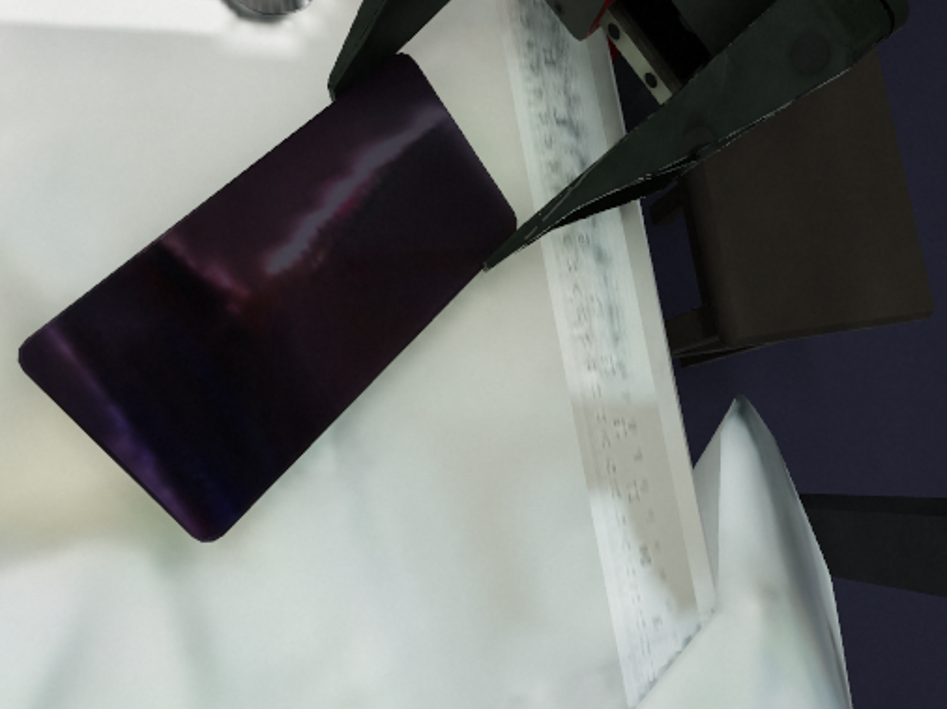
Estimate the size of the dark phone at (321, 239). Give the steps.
Real size ~ 14.7 cm
Endpoints: (107, 454), (448, 113)
Apparent size = sqrt((448 - 107)**2 + (454 - 113)**2) = 482 px
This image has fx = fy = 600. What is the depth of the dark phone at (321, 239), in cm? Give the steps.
Distance from the camera = focal length * real size / apparent size = 600 * 14.7 / 482 = 18.3 cm
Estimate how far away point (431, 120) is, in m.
0.202
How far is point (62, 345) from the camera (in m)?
0.159
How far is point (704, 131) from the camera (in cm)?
15.7
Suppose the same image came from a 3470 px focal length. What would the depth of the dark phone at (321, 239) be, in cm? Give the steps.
Distance from the camera = focal length * real size / apparent size = 3470 * 14.7 / 482 = 105.8 cm
